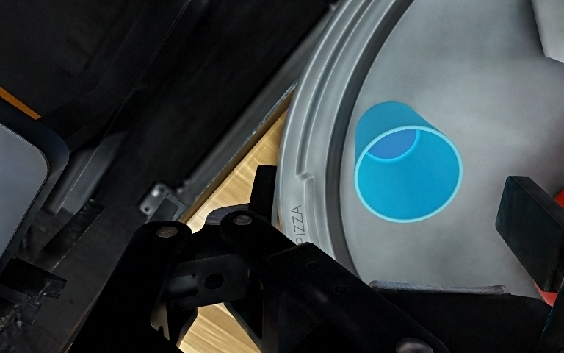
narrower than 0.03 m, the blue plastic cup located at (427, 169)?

nope

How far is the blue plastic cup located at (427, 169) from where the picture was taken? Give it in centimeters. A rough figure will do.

20

